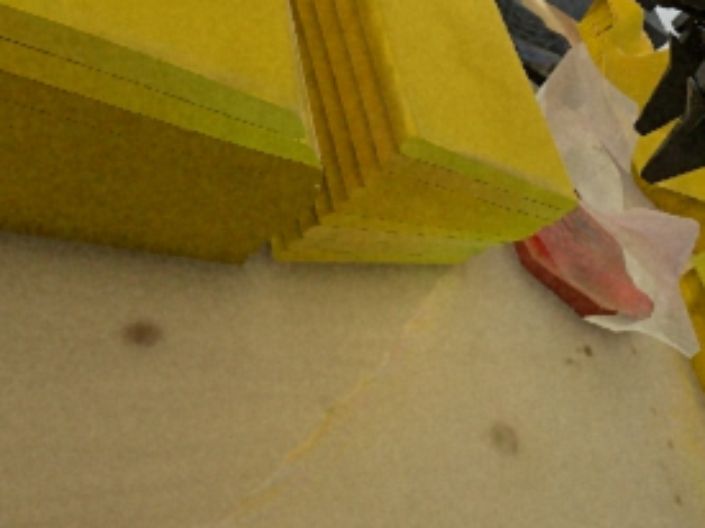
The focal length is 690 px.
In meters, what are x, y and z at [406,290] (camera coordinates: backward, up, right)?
(-0.368, -0.013, 0.033)

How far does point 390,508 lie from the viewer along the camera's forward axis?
0.302m

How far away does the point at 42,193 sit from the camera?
0.261 metres

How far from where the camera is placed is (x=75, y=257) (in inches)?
11.27

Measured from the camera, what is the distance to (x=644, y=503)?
0.390 metres

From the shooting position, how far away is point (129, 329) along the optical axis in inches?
11.15

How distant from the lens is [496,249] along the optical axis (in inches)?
16.92

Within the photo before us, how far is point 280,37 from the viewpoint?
0.253 meters

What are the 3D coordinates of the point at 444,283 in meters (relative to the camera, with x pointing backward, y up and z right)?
(-0.388, -0.010, 0.056)

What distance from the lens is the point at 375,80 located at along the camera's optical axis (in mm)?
286

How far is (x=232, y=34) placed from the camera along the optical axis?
0.238m
